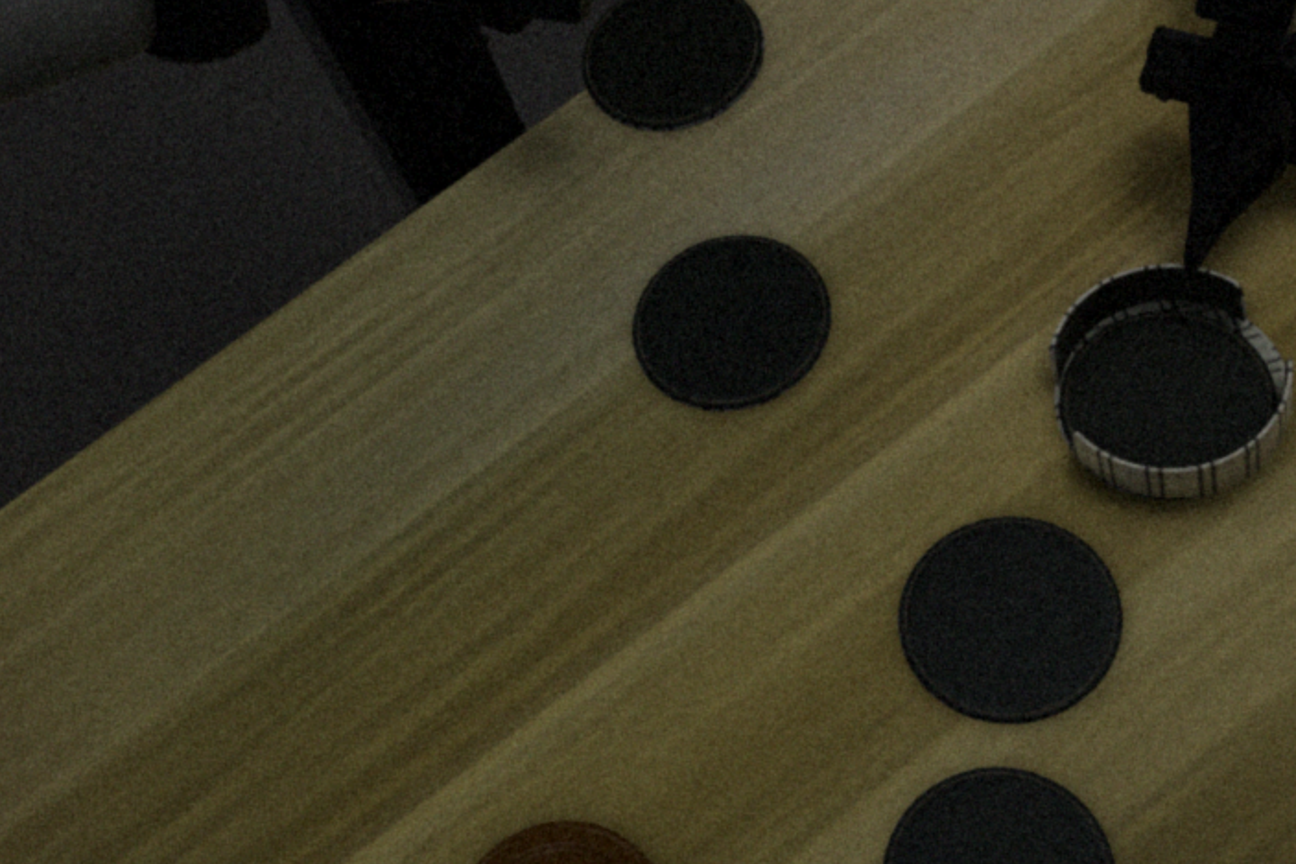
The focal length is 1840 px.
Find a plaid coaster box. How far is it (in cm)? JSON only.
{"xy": [1149, 290], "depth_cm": 91.9}
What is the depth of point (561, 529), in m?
0.939
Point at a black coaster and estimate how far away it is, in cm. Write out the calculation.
Location: (681, 83)
Opposite edges: (583, 55), (763, 55)
Span in pixels = 763 - 583 = 180 px
True span ~ 10.6 cm
Distance = focal length * true span / span in pixels = 1840 * 10.6 / 180 = 108.4 cm
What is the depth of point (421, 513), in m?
0.958
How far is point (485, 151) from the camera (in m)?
1.413
